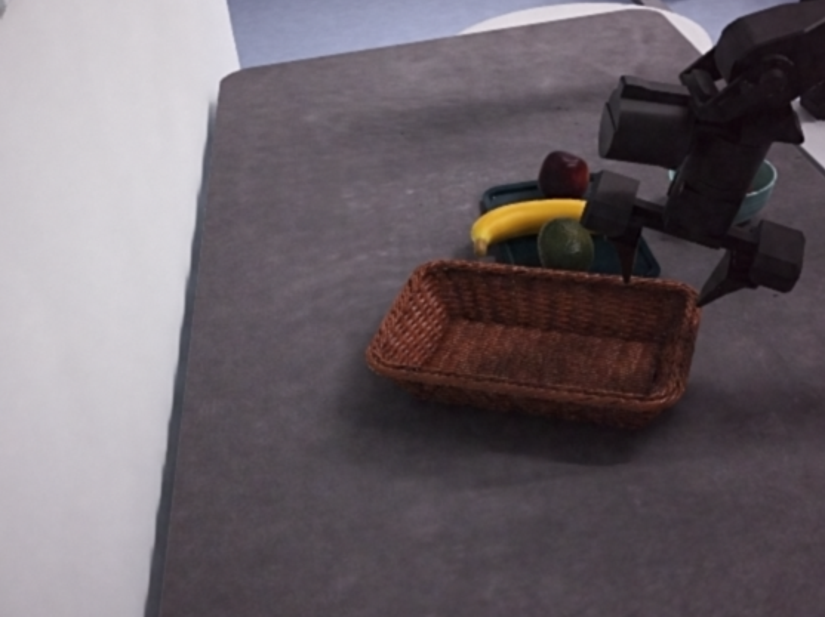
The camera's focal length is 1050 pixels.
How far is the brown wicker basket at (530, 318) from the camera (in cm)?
100.9
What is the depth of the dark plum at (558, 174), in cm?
127.2
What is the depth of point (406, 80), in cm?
176.0
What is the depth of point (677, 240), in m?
1.239
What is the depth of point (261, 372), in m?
1.133
